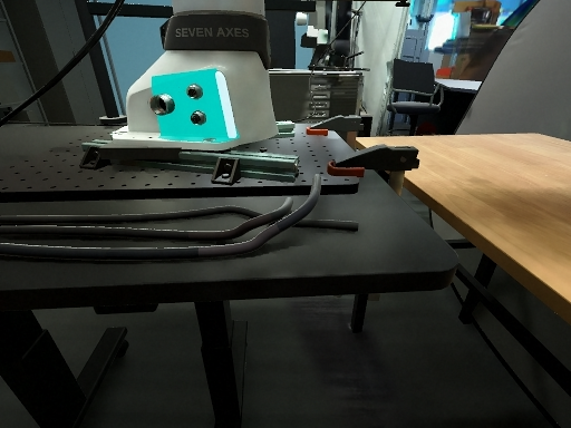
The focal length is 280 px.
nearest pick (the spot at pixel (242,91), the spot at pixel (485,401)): spot at pixel (242,91)
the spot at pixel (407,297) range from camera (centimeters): 128.1
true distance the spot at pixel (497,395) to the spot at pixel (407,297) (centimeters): 44.6
